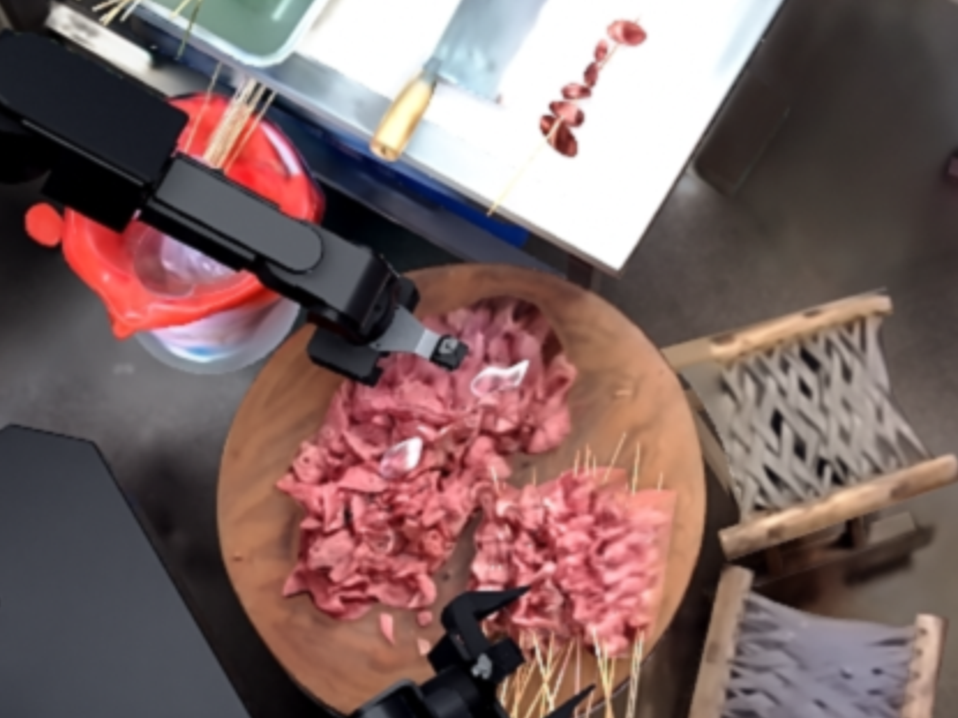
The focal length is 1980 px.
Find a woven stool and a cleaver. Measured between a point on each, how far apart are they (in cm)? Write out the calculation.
Woven stool: at (781, 465), depth ≈ 213.2 cm
Cleaver: at (513, 21), depth ≈ 199.5 cm
Offset in the image plane ≈ 54.2 cm
Depth offset = 213.2 - 199.5 = 13.7 cm
Distance = √(offset in the image plane² + depth offset²) = √(54.2² + 13.7²) = 55.9 cm
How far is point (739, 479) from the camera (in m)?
2.123
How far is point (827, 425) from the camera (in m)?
2.156
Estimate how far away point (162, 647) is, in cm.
199.4
